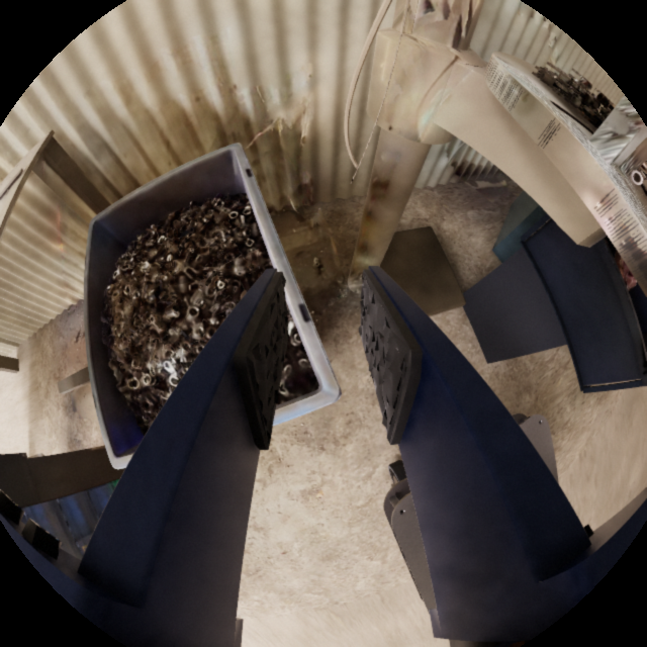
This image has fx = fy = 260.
Can you tell how far the bin at (123, 441) is from the camera in cm? Leave out the unit. 24.6
How far is the point at (220, 308) located from the bin at (123, 441) in cm? Leave out the unit. 22.7
How much farther away does the point at (89, 419) sit than the point at (559, 191) in cm? Leave out the unit. 63.1
For the point at (465, 196) and the point at (577, 263), whose distance to the camera is larger? point at (465, 196)
When you look at this picture and think about how far things are from the camera, which would you say is nearer, the point at (533, 487) or the point at (423, 51)? point at (533, 487)
Say how far the point at (465, 196) is from the point at (423, 51). (in cm) Leave out the unit. 120.6
what depth is the point at (220, 308) at
(in cm) Leave out the unit. 31.2
